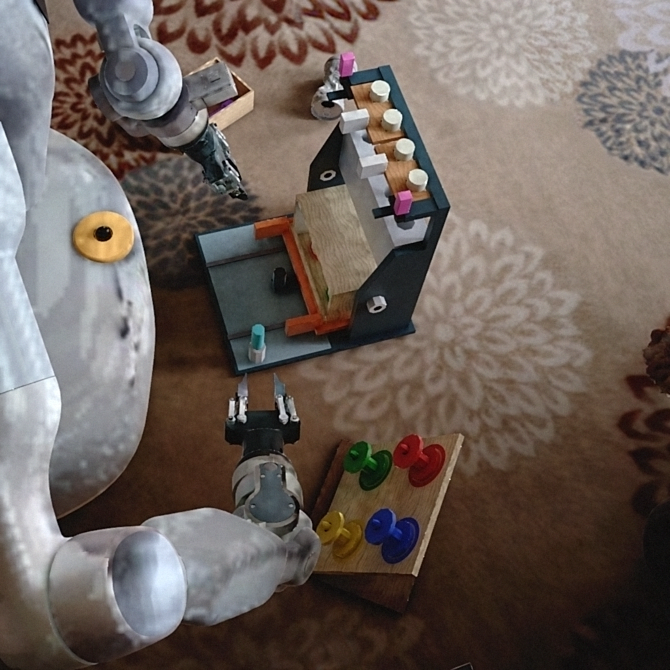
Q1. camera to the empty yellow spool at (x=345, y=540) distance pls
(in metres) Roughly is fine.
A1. 1.3 m.

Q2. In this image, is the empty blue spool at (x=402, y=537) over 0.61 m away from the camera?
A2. Yep.

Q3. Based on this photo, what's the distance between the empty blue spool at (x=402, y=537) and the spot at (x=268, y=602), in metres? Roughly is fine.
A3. 0.2 m.

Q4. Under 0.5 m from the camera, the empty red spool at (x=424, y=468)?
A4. Nope.

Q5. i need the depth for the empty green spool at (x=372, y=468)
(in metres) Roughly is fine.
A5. 1.3 m.

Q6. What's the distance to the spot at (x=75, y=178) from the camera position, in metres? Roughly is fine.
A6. 1.3 m.

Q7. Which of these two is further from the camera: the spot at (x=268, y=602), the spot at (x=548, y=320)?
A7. The spot at (x=548, y=320).

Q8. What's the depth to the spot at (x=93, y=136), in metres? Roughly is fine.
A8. 1.6 m.

